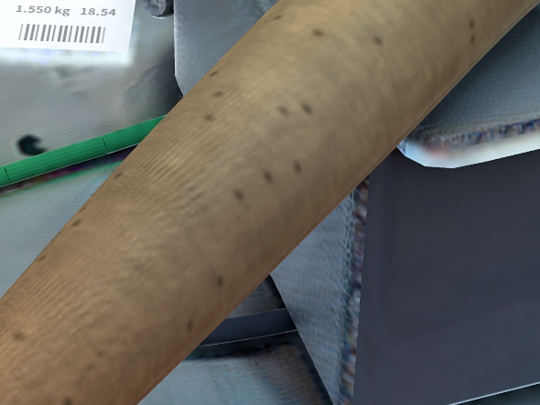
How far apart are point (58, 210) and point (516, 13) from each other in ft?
0.79

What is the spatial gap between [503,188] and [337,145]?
0.365 ft

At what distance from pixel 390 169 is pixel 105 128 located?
220mm

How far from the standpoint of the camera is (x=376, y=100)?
0.49m

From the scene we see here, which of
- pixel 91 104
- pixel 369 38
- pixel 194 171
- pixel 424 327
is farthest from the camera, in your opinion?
pixel 91 104

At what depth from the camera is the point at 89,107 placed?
2.496 ft

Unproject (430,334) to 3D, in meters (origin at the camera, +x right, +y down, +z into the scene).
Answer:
(0.050, 0.041, 0.611)

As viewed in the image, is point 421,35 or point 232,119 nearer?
point 232,119

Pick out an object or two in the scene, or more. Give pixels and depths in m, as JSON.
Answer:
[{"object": "green cable", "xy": [21, 173], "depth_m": 0.724}, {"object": "long brown yam root", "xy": [2, 397], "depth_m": 0.424}, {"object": "white price label", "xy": [14, 25], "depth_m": 0.792}]

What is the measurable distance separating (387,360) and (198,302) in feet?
0.56

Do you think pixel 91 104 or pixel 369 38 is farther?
pixel 91 104

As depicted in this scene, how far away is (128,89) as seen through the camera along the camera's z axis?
0.77 metres

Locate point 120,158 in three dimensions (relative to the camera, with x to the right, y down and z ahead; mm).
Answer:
(-57, -17, 740)

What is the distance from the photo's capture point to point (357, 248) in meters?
0.58

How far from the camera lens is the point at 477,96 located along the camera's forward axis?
1.779 ft

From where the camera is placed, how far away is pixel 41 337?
432mm

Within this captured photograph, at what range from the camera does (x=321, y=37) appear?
488 millimetres

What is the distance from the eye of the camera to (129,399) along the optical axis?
0.44 meters
